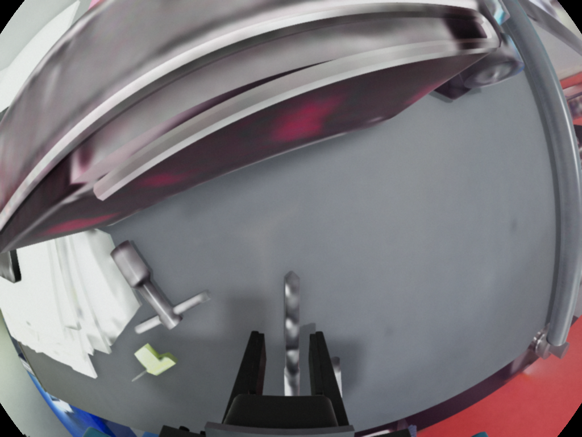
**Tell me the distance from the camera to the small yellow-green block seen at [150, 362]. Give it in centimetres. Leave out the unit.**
13.3

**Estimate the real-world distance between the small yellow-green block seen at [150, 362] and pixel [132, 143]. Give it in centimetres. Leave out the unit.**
16.9

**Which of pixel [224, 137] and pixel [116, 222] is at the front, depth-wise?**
pixel [224, 137]

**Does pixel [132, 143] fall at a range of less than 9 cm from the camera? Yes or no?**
yes

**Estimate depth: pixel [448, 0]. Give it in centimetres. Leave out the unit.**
3.5

